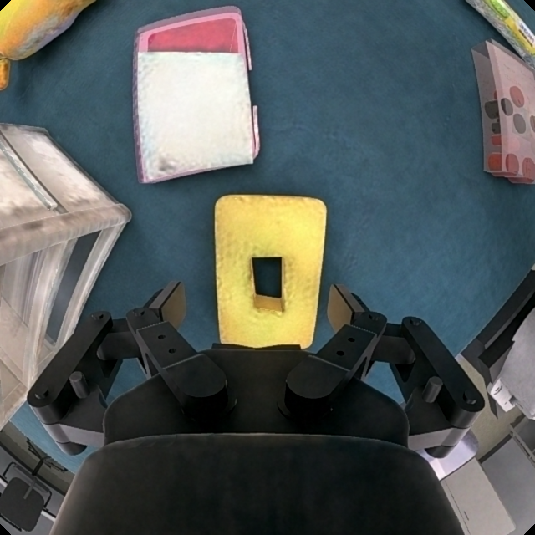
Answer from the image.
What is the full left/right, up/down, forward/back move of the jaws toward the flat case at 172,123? Left: 5.4 cm, up: 10.7 cm, forward: 2.2 cm.
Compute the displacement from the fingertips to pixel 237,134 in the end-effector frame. Left: 1.1 cm, up: 9.6 cm, forward: 2.1 cm.
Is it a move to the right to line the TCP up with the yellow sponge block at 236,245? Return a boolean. False
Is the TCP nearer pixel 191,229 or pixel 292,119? Pixel 191,229.
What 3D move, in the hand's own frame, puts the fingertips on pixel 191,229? Left: 4.8 cm, up: 3.3 cm, forward: 4.4 cm.
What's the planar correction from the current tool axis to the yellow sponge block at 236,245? Left: 1.3 cm, up: 2.6 cm.
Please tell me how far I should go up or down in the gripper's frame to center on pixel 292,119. Up: 11.2 cm.
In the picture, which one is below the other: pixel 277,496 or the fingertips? Pixel 277,496.
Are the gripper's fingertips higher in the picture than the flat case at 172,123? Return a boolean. False.
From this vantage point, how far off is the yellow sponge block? 16.1 cm.
